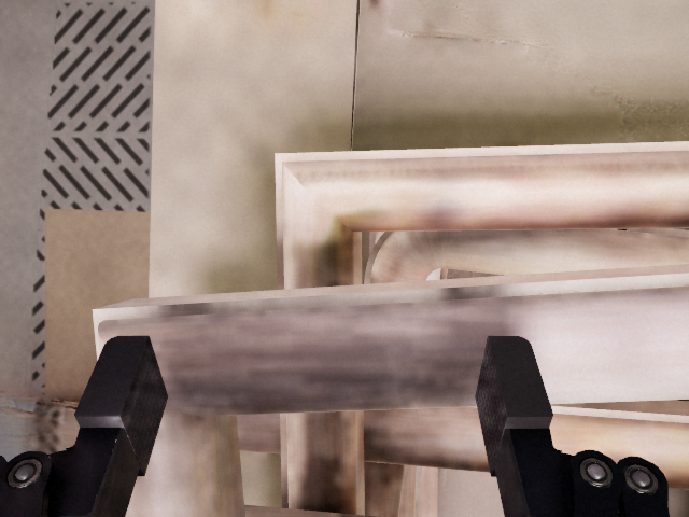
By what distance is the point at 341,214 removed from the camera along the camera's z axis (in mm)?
245

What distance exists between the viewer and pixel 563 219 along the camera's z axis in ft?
0.766

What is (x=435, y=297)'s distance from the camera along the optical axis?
17.2cm

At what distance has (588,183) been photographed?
0.747 ft

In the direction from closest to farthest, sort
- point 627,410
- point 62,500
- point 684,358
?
point 62,500 < point 684,358 < point 627,410

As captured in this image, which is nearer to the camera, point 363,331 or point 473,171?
point 363,331

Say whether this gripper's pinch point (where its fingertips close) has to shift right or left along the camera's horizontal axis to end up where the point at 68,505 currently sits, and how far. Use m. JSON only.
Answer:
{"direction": "left", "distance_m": 0.036}

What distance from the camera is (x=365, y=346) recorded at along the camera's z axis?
16.3 cm

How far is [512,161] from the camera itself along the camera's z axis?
0.774ft

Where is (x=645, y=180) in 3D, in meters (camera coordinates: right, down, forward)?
(0.115, -0.030, 0.225)

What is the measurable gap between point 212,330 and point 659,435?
0.216m

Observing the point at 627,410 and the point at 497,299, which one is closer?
the point at 497,299

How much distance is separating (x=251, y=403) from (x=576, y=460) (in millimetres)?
102

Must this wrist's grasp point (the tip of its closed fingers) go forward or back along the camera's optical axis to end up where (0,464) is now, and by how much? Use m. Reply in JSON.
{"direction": "back", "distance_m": 0.023}

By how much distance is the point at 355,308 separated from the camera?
17.2cm

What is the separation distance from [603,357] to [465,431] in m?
0.140

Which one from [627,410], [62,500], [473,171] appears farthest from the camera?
[627,410]

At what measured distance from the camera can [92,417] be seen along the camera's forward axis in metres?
0.097

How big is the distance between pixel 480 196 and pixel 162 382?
6.11 inches

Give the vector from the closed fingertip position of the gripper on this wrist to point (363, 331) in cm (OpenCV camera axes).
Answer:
(1.0, -0.3, 5.0)

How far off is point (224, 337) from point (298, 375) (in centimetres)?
2.4

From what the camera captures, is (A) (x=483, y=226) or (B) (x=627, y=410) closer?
(A) (x=483, y=226)

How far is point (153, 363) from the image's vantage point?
113 mm

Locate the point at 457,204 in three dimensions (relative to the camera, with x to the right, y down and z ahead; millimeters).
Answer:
(45, -22, 236)

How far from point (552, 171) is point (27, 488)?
204mm

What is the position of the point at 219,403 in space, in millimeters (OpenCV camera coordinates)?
(-36, 42, 172)

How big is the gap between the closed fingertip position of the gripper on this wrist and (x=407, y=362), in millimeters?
52
